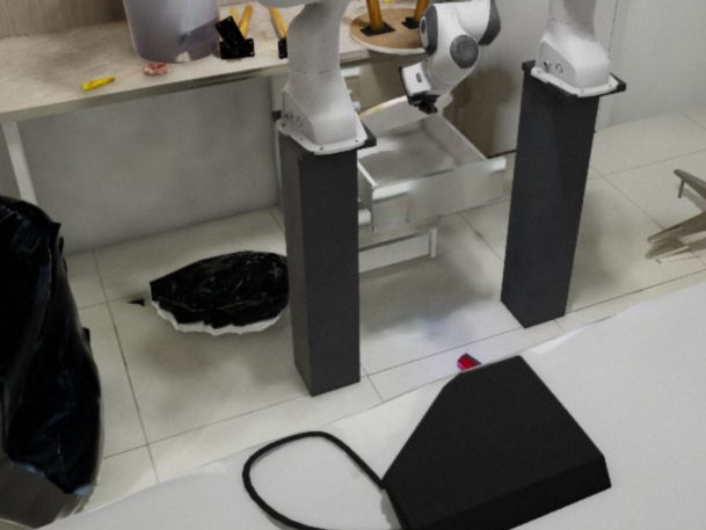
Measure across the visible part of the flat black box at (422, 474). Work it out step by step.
True span ≈ 50.1 cm
Edges: (286, 525), (574, 418)
Apparent span = √((574 − 286)² + (525 − 418)²) = 307 px
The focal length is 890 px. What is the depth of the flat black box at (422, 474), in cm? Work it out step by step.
Depth = focal length × true span ÷ apparent span = 890 × 50.1 ÷ 307 = 145.2 cm
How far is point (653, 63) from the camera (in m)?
3.517
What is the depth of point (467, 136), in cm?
329.5
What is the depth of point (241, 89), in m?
2.805
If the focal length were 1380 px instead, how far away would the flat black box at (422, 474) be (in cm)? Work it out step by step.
Depth = focal length × true span ÷ apparent span = 1380 × 50.1 ÷ 307 = 225.2 cm
